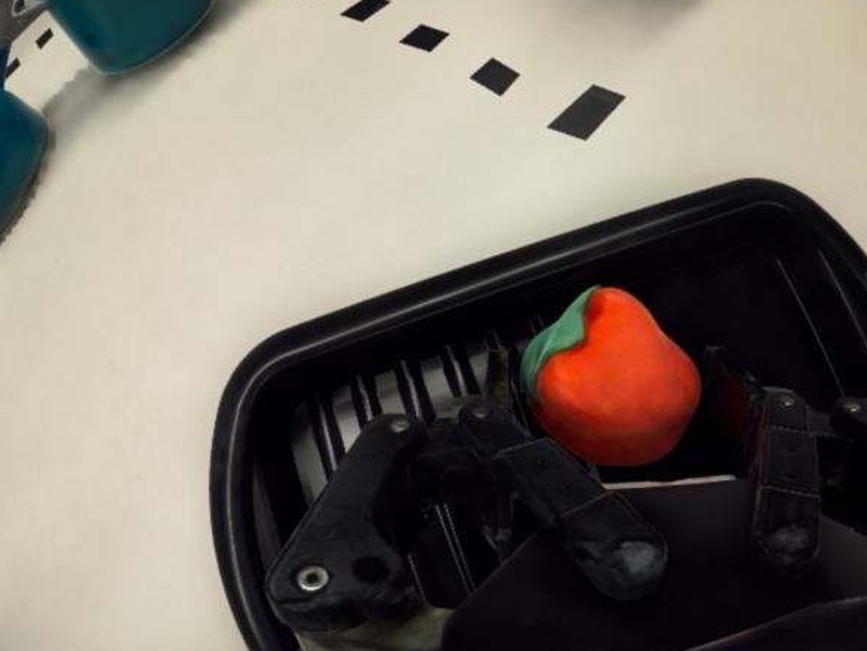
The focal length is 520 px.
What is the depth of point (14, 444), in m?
0.179
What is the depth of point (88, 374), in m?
0.190
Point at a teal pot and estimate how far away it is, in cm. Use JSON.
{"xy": [141, 8], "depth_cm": 22.1}
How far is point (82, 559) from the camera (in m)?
0.161
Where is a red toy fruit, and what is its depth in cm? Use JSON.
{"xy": [615, 415], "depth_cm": 13.1}
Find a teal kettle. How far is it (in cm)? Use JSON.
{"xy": [9, 144], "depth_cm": 20.9}
